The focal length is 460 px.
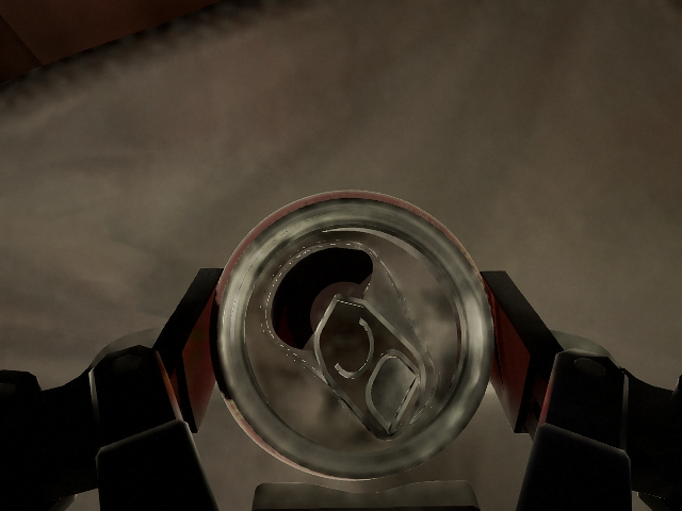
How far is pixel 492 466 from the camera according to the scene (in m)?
0.26

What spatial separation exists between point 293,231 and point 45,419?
0.06 m

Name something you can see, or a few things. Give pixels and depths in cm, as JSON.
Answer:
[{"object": "red soda can", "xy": [305, 363], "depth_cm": 9.1}]

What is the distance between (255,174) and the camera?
0.25m

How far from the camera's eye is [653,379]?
26.3cm

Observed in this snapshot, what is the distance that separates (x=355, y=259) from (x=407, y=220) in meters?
0.12

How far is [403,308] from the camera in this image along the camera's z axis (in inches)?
3.63

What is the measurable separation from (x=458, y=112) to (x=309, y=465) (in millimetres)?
239

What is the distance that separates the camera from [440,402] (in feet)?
0.30

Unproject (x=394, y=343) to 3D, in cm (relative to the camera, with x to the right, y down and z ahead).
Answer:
(1.0, 1.6, 8.6)

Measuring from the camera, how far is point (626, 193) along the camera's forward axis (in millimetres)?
232

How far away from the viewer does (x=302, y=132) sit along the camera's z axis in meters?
0.24

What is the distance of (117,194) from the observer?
22.6 centimetres

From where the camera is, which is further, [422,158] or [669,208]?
[422,158]

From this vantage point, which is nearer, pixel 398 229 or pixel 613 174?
pixel 398 229

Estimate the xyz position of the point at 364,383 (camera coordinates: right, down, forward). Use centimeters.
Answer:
(0.4, 2.4, 8.6)

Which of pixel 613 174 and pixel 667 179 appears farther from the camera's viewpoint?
pixel 613 174

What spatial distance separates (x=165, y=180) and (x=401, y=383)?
18.2cm
